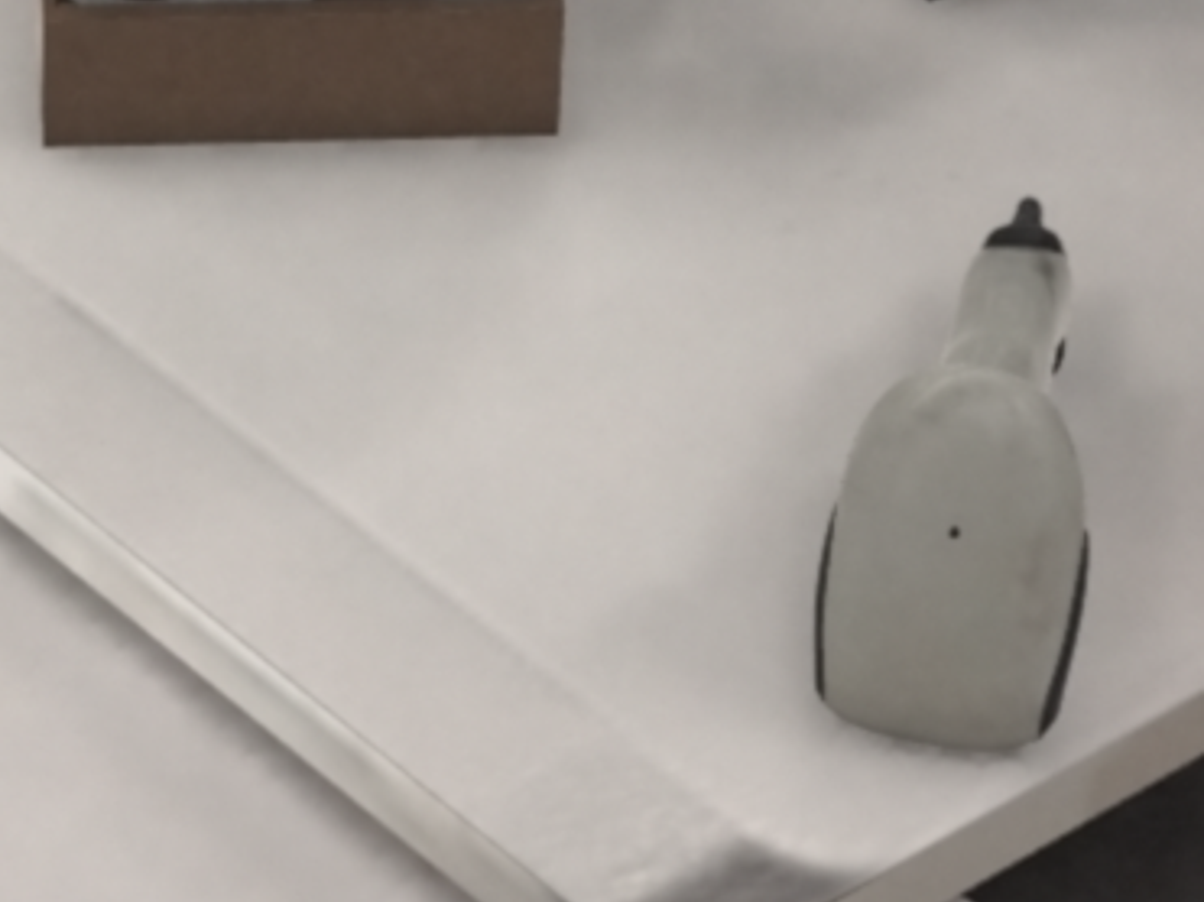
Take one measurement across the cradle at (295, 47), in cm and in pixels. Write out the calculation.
Real size ≈ 15.2 cm
Edges: (35, 47), (564, 47)
Apparent size = 564 - 35 = 529 px
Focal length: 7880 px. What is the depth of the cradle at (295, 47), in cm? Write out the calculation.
Distance from the camera = focal length · real size / apparent size = 7880 · 15.2 / 529 = 226.4 cm
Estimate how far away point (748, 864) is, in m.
2.038
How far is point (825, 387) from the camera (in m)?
2.195
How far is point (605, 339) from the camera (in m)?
2.211
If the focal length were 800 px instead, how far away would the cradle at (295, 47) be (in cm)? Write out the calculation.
Distance from the camera = focal length · real size / apparent size = 800 · 15.2 / 529 = 23.0 cm
